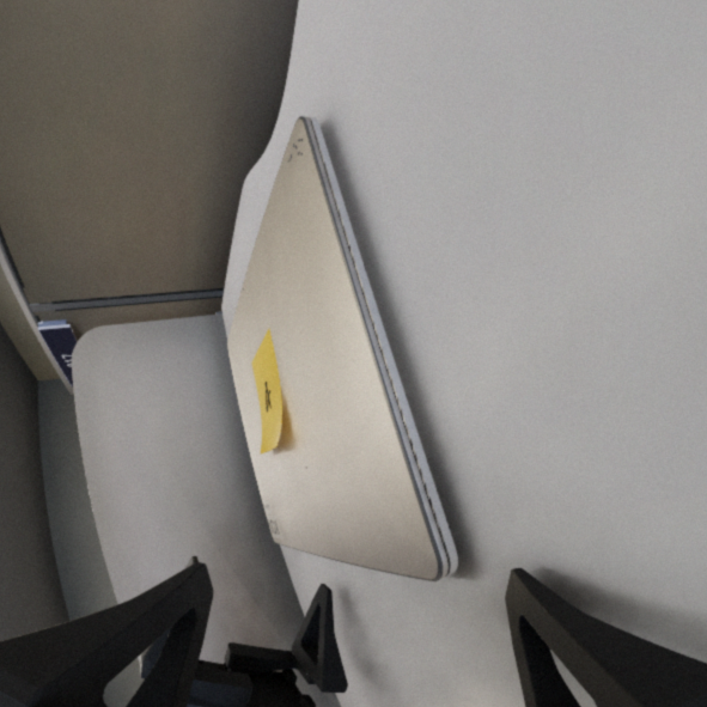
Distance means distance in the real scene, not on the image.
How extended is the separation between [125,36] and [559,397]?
353 mm

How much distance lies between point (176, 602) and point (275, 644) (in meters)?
0.411

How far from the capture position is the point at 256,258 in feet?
0.991

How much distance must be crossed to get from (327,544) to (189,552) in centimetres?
26.6

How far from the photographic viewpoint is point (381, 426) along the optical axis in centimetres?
16.5

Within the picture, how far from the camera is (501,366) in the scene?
0.403 feet

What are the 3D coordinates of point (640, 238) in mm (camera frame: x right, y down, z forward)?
(59, -22, 76)

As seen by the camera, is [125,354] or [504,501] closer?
[504,501]

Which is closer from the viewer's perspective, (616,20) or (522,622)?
(616,20)

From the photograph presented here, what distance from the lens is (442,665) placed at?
182 mm

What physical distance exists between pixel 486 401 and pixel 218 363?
1.525 feet

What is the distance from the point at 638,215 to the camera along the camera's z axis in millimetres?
76

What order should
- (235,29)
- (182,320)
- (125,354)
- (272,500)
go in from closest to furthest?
(235,29) < (272,500) < (125,354) < (182,320)

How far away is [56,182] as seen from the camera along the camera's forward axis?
33.7 cm

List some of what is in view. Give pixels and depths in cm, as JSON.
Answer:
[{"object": "yellow sticky note", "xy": [273, 396], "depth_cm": 29.9}, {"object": "closed silver laptop", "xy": [372, 486], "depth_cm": 17.8}]

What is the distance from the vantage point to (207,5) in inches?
9.43

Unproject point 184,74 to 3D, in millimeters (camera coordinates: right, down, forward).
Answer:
(-140, -215, 289)

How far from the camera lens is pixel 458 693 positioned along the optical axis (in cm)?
17.1
